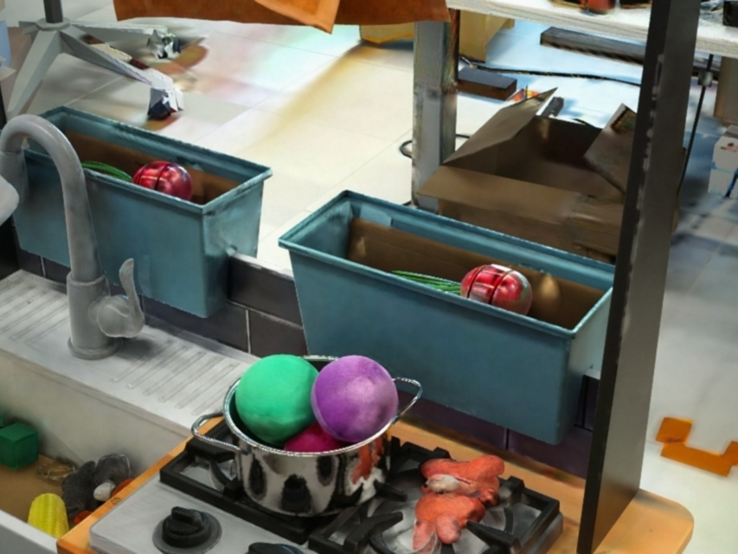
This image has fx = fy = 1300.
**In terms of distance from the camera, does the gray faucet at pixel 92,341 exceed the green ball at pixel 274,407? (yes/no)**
yes

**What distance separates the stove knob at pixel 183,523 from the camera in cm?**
95.3

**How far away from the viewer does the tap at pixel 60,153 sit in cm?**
110.8

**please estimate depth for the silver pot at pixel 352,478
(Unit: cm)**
93.6

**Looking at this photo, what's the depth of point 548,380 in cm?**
96.4

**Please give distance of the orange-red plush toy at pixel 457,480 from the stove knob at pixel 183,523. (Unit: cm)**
20.3

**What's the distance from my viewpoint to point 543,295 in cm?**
102.7

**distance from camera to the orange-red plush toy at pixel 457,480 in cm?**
96.0

